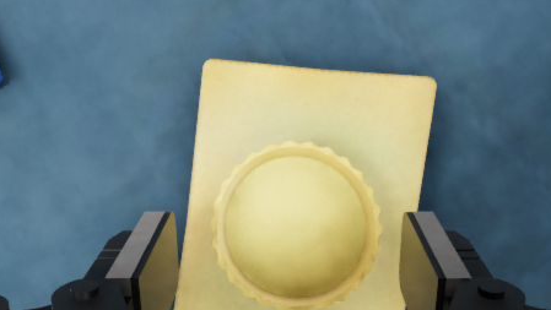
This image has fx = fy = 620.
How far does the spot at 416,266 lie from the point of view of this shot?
5.5 inches
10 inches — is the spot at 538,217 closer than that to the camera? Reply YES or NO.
YES
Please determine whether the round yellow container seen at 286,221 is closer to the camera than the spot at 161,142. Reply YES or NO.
YES
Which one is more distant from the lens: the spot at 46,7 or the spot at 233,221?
the spot at 46,7
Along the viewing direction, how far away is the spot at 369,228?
6.9 inches
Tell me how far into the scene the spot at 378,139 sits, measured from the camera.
7.3 inches
